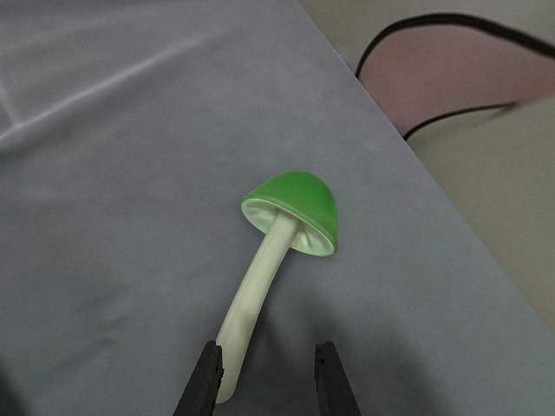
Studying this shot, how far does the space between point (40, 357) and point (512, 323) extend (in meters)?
0.381

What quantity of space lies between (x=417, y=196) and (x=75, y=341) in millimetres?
305

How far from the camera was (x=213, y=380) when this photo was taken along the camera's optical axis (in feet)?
0.235

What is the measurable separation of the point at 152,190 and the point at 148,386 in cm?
13.7

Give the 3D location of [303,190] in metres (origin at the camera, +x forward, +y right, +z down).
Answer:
(0.117, 0.014, -0.010)

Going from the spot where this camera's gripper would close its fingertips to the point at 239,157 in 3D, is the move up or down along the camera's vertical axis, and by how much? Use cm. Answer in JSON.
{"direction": "up", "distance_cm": 10.7}

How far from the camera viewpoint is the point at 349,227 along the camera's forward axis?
0.632 ft

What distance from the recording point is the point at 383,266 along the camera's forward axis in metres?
0.189

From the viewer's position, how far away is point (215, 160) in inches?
7.25

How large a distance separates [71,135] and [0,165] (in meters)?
0.048

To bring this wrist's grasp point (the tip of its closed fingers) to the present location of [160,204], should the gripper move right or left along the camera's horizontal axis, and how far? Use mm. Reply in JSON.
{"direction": "left", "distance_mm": 91}

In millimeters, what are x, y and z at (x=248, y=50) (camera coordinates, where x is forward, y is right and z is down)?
(222, -31, -168)

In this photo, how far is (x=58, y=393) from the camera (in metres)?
0.128

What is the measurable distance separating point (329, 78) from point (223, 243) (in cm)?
21.4

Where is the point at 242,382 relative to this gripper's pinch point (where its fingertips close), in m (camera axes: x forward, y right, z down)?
(0.063, -0.022, 0.062)

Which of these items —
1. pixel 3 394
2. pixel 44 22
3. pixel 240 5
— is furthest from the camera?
pixel 240 5

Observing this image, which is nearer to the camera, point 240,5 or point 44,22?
point 44,22

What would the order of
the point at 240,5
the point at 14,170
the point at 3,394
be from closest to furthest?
the point at 3,394 < the point at 14,170 < the point at 240,5

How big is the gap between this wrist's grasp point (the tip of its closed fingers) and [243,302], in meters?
0.047

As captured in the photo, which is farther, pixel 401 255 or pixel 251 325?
pixel 401 255

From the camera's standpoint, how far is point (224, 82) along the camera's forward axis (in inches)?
8.14

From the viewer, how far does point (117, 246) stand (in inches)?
6.05

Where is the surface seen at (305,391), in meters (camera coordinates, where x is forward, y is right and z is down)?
(0.153, 0.021, 0.135)

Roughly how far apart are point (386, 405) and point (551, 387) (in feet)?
0.558

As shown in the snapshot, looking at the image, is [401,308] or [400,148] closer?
[401,308]

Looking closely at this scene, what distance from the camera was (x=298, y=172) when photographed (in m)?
0.135

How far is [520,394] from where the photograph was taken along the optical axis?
18.3cm
